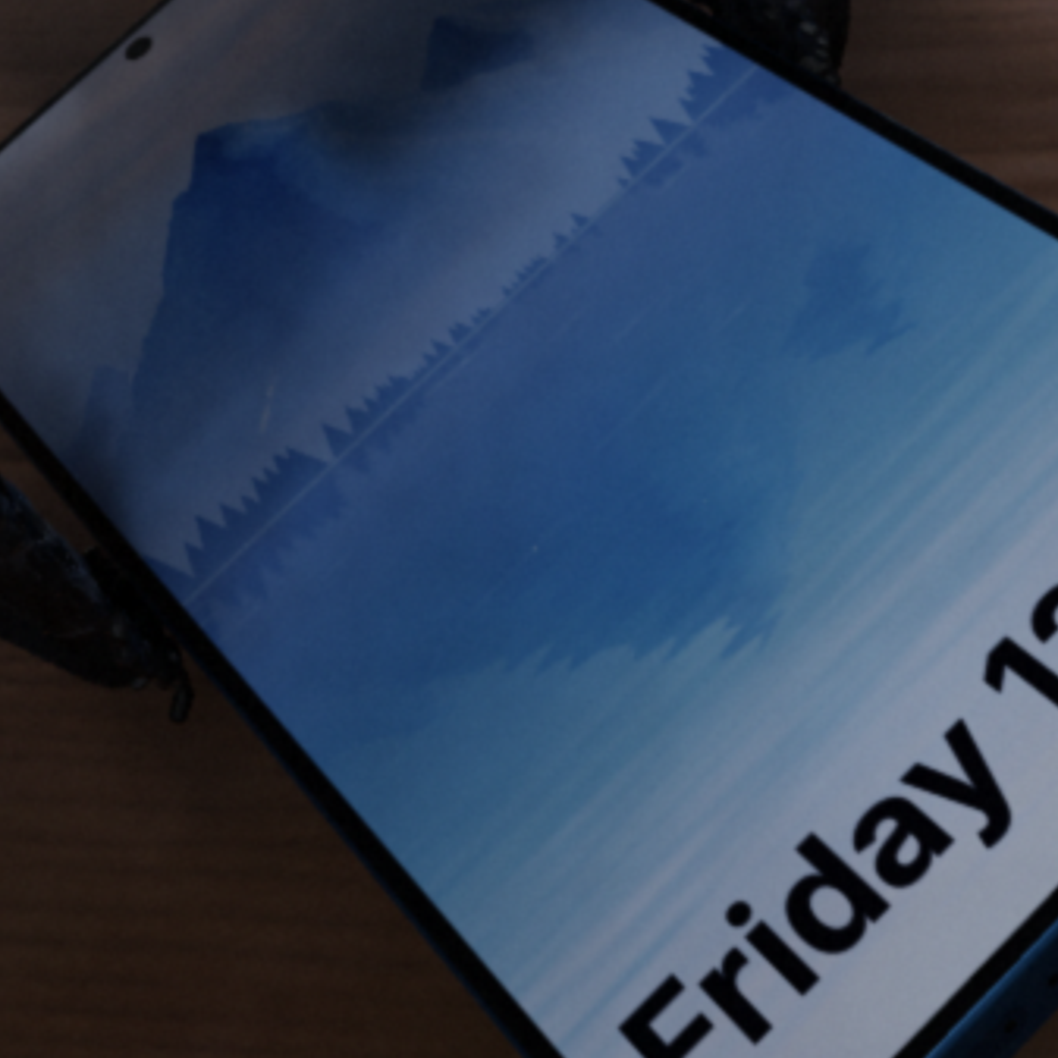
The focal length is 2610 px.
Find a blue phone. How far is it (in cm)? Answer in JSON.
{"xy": [350, 321], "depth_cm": 24.1}
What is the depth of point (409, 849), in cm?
19.8
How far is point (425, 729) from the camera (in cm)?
20.5
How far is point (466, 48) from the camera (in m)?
0.260
